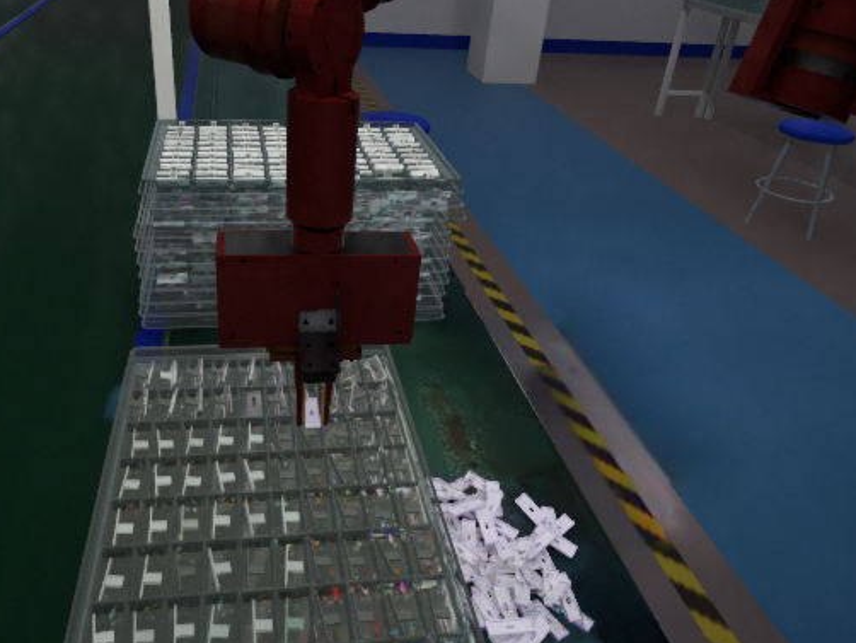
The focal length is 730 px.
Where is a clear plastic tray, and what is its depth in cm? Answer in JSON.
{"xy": [304, 596], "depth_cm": 46.9}
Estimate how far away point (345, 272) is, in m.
0.51
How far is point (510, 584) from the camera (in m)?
0.58
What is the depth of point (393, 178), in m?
0.88
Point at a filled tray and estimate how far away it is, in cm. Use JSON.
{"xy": [167, 173], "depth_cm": 85.0}
